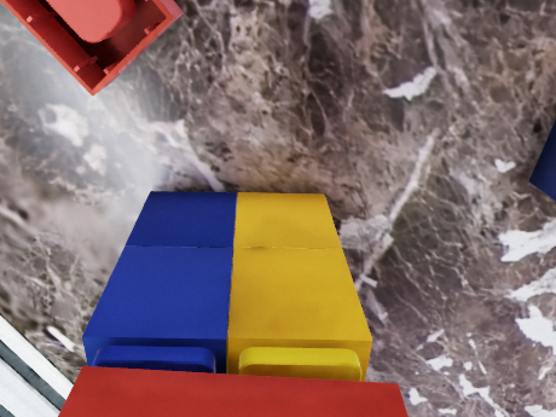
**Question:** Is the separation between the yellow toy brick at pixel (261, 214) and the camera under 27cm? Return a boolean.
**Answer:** true

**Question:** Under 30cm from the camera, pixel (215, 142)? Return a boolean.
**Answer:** true

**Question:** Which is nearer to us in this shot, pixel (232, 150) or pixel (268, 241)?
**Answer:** pixel (268, 241)

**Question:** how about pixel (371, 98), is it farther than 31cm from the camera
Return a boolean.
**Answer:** false

